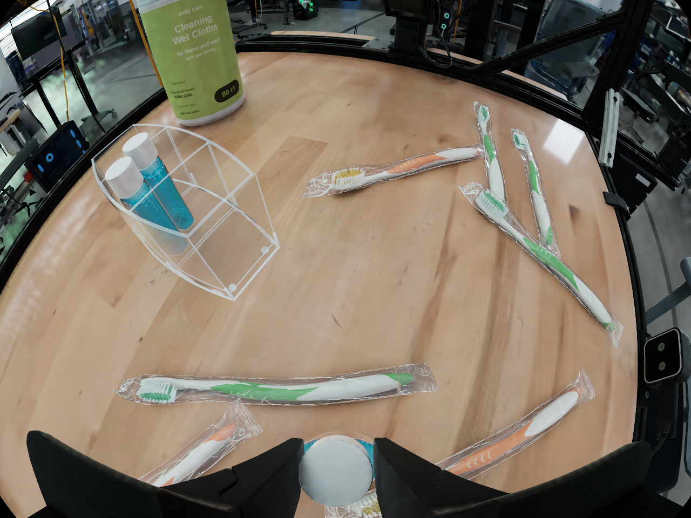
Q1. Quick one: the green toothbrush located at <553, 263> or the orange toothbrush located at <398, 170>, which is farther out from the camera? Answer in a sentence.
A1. Between the orange toothbrush located at <398, 170> and the green toothbrush located at <553, 263>, the more distant from the lens is the orange toothbrush.

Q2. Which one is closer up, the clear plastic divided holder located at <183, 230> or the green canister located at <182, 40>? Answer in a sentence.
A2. Comparing the clear plastic divided holder located at <183, 230> and the green canister located at <182, 40>, the smaller distance from the camera belongs to the clear plastic divided holder.

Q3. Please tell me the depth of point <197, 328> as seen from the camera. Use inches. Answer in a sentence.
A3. The range from the camera to point <197, 328> is 7.3 inches.

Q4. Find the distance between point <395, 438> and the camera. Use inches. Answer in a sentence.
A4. The distance between the lens and point <395, 438> is 5.9 inches.

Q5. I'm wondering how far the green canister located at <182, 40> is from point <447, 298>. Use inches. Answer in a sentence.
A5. The green canister located at <182, 40> lies at a distance from point <447, 298> of about 14.7 inches.

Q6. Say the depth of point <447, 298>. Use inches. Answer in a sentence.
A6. In this image, the depth of point <447, 298> is roughly 7.9 inches.

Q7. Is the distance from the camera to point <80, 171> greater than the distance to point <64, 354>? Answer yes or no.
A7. yes

